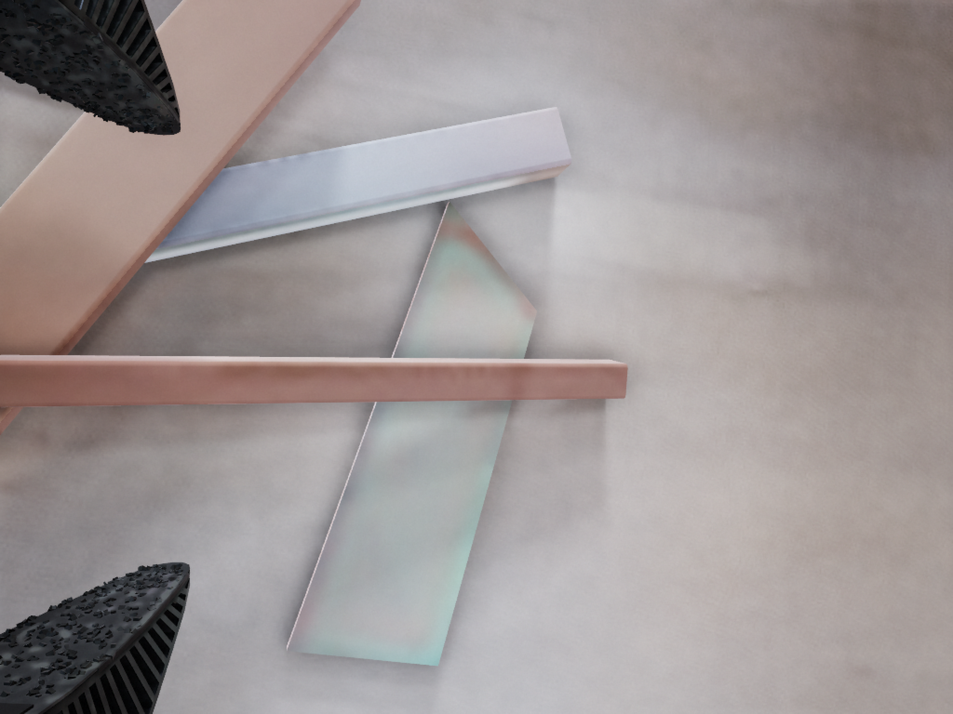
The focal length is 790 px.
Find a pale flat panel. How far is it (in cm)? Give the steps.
Pixel: (445, 446)
Endpoints: (337, 508), (471, 545)
Span in the image = sqrt((471 - 337)^2 + (545 - 508)^2) = 139 px
Actual span ≈ 4.8 cm
Depth = focal length * actual span / span in the image = 790 * 4.8 / 139 = 27.3 cm
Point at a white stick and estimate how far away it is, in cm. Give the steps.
Pixel: (506, 157)
Endpoints: (344, 146), (359, 217)
Span in the image = sqrt((359 - 344)^2 + (217 - 146)^2) = 73 px
Actual span ≈ 2.5 cm
Depth = focal length * actual span / span in the image = 790 * 2.5 / 73 = 27.1 cm
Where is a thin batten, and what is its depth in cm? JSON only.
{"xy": [449, 376], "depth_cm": 25.4}
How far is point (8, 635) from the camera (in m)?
0.142
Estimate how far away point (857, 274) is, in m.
0.322
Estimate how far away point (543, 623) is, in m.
0.279
